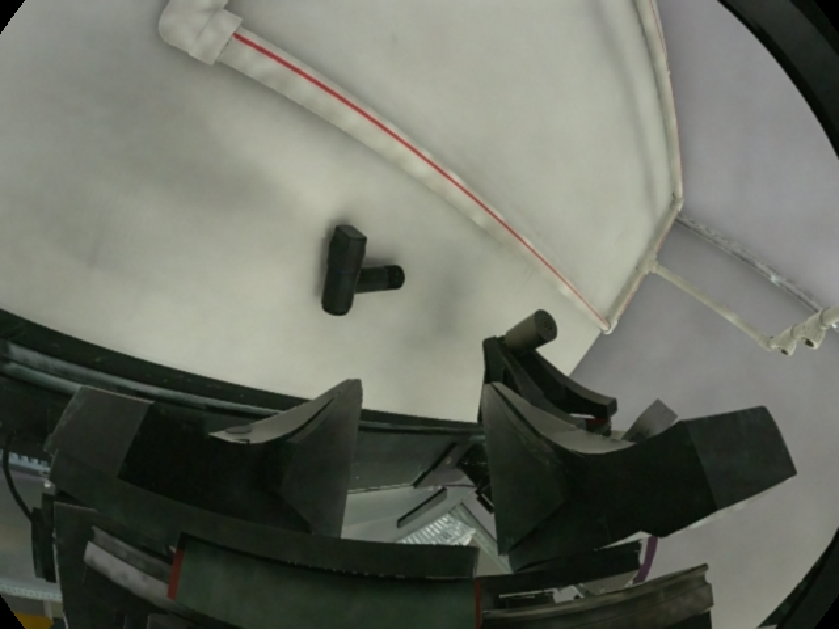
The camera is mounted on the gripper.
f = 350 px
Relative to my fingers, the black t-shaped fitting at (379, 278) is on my left.
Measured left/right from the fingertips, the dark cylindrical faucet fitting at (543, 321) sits 9.7 centimeters to the right.
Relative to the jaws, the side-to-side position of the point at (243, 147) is 10.7 centimeters to the left.
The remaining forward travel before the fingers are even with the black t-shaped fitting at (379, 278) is 11.9 centimeters.
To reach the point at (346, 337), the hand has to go left.
